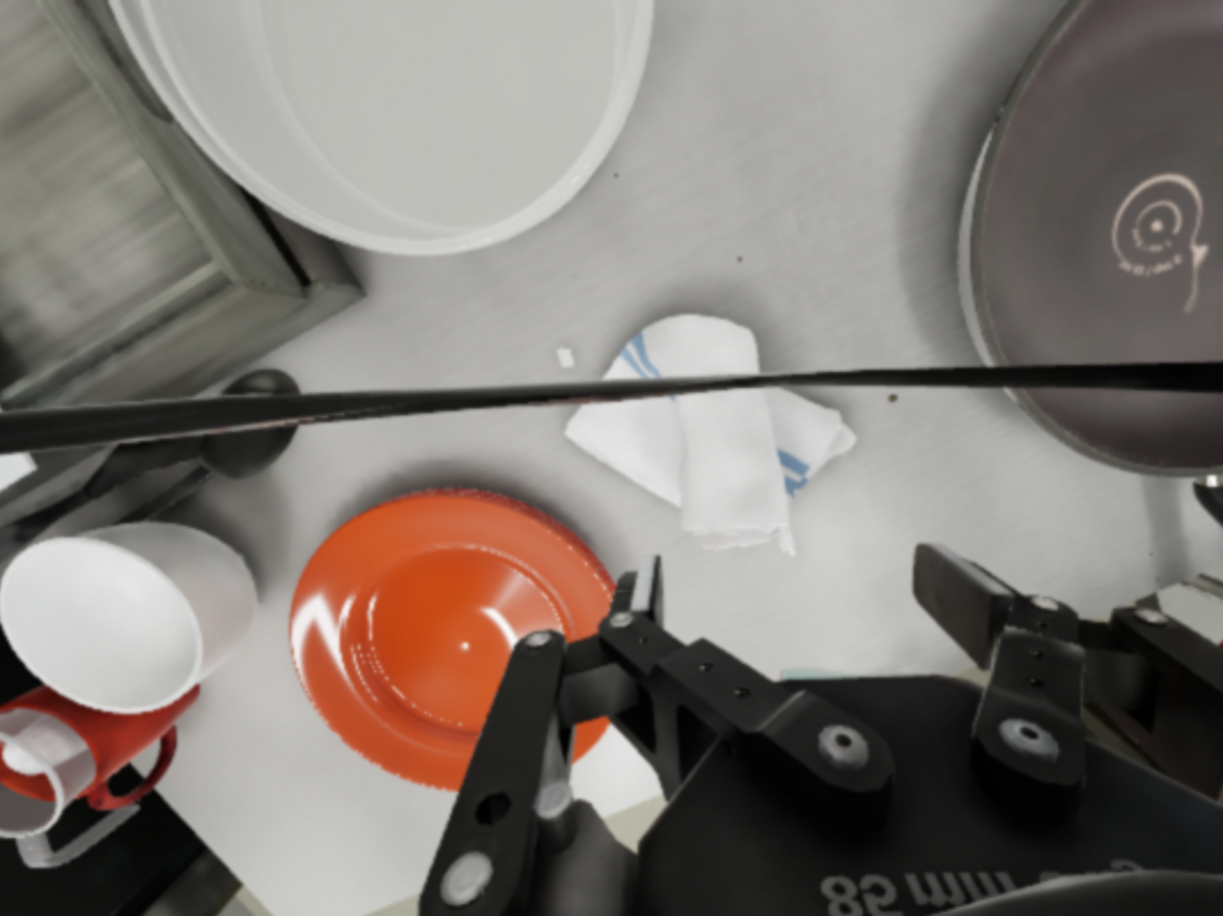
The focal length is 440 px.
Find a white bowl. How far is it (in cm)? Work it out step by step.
Location: (184, 595)
Edge pixels: (112, 525), (150, 711)
Apparent size = √((150 − 112)² + (711 − 525)²) = 190 px
Physical size ≈ 13.0 cm
Depth = focal length × physical size / apparent size = 440 × 13.0 / 190 = 30.1 cm
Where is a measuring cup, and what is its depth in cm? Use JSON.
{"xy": [40, 728], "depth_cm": 29.6}
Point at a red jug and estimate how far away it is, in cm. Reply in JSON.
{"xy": [141, 728], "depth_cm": 33.5}
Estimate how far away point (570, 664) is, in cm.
10.1
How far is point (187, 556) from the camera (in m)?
0.30
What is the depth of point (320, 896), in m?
0.44
